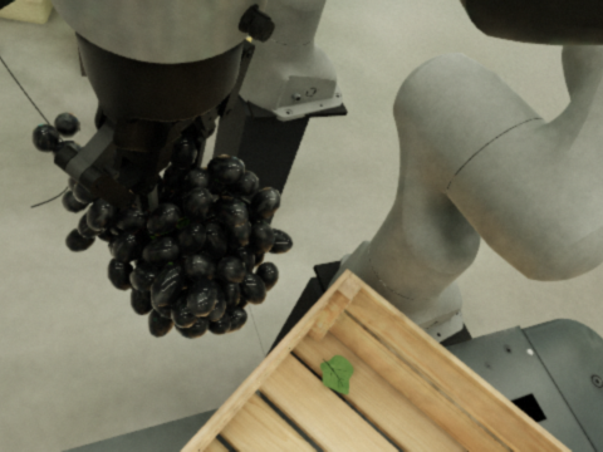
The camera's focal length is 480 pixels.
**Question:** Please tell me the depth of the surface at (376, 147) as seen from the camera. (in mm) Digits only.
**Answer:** 1700

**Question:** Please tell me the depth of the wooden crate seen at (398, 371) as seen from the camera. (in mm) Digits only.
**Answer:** 646

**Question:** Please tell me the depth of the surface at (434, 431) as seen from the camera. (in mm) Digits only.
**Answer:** 654

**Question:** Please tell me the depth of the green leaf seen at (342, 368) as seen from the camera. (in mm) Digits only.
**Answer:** 667

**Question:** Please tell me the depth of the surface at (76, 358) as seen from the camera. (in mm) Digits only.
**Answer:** 1035

